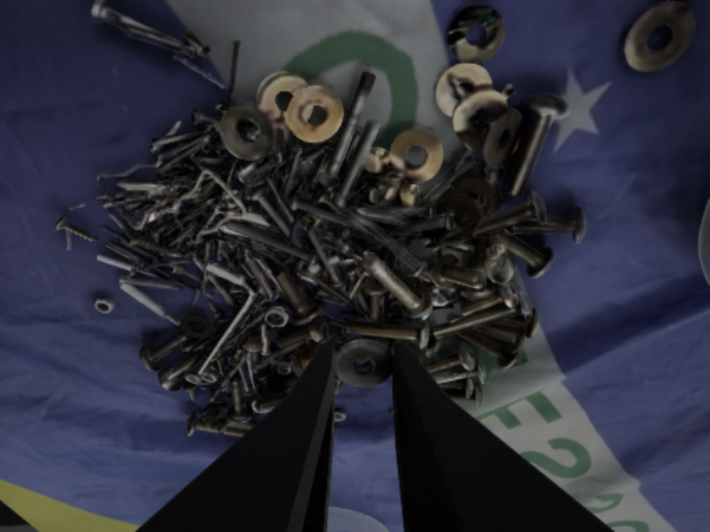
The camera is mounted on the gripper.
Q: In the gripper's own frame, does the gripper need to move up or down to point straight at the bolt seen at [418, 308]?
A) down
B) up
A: A
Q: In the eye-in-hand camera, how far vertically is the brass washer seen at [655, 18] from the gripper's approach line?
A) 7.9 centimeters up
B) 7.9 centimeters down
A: A
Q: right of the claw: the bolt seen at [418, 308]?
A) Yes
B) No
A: A
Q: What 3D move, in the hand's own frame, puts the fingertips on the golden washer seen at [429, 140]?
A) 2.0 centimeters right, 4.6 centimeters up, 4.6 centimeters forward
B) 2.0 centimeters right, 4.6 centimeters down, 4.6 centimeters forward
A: A
